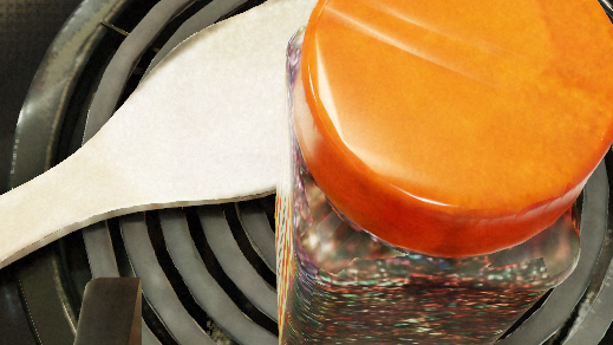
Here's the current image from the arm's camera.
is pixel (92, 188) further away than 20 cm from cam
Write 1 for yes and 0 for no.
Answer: 1
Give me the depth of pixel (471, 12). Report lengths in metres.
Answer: Maybe 0.185 m.
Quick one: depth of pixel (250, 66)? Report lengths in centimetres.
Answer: Roughly 33.7 cm from the viewpoint.
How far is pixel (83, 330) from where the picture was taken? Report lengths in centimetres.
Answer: Pixel (83, 330) sits about 13.2 cm away.
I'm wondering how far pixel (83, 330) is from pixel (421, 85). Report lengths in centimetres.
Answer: About 7.6 cm, straight-line.
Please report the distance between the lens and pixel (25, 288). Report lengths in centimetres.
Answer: Roughly 31.7 cm.
